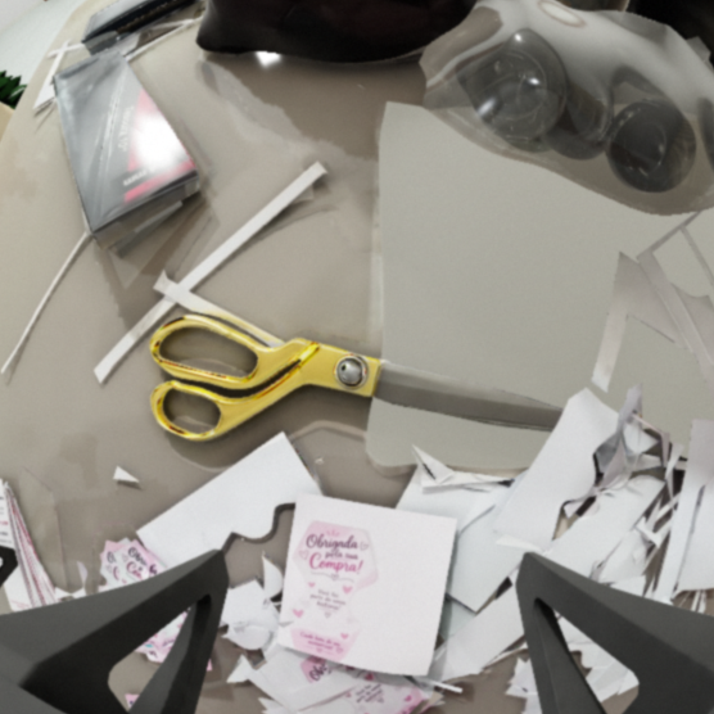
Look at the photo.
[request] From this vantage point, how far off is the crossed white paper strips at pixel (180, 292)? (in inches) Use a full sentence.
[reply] The crossed white paper strips at pixel (180, 292) has a depth from the camera of 9.1in.
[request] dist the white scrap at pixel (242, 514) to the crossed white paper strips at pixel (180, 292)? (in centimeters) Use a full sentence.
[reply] Taking depth into account, the white scrap at pixel (242, 514) and the crossed white paper strips at pixel (180, 292) are 14.2cm apart.
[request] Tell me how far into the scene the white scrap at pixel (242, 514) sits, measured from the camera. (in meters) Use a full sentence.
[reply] The distance between the lens and the white scrap at pixel (242, 514) is 0.204m.
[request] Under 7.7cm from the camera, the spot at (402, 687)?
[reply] no
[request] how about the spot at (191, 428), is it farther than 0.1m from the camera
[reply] yes
